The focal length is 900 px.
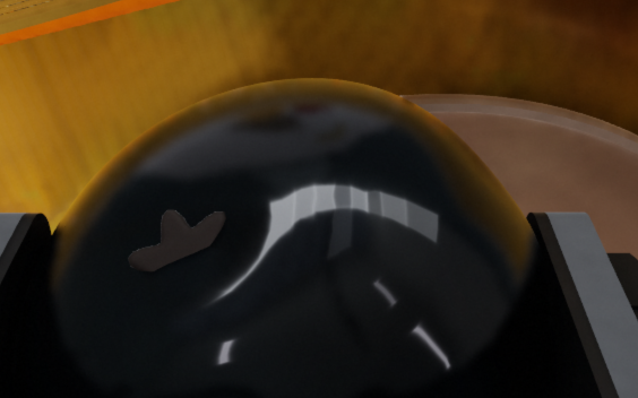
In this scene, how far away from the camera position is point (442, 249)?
0.089 metres

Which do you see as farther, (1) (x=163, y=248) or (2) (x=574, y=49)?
(2) (x=574, y=49)

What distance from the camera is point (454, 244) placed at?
0.295 feet

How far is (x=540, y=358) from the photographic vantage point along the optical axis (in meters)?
0.098

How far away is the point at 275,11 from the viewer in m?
0.206

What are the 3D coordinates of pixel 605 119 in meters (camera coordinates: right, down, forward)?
(0.071, -0.020, 0.222)

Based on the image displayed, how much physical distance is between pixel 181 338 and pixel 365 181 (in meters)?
0.024

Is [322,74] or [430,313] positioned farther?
[322,74]

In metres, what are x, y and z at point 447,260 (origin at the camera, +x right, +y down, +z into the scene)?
(0.013, 0.006, 0.089)

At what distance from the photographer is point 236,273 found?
0.087 metres

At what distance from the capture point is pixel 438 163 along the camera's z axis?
3.76 inches

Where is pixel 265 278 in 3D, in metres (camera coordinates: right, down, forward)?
(-0.005, 0.008, 0.086)

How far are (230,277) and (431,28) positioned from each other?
0.445 feet

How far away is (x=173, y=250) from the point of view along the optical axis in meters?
0.090

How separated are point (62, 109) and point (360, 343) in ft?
0.502

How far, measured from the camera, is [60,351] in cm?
9.2

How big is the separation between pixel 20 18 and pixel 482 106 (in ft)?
0.345

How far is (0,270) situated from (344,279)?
4.1cm

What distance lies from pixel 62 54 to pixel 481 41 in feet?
0.320

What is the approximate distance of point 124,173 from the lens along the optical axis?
10.2 cm
